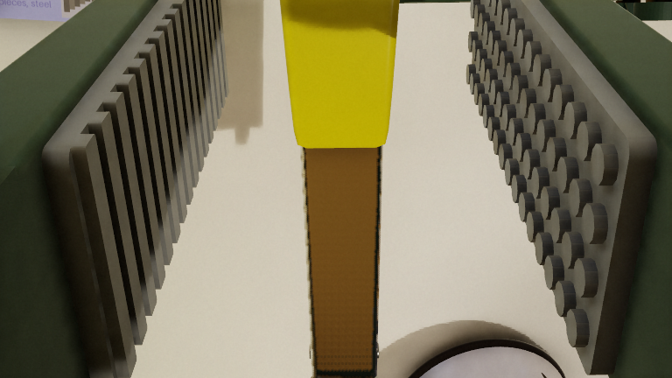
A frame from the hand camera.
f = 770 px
Q: lateral offset of the spot at pixel column 422, row 47 from the gripper fingers?
A: Right by 27 mm
Q: sideways move needed to align with the spot at pixel column 241, row 171?
A: Left by 36 mm
Q: The spot at pixel column 241, row 171: still ahead of the fingertips after they advance 200 mm in the direction they face? Reply YES or NO.
A: NO
Q: gap between jaw tips and the yellow-tipped stapler?
A: About 18 mm
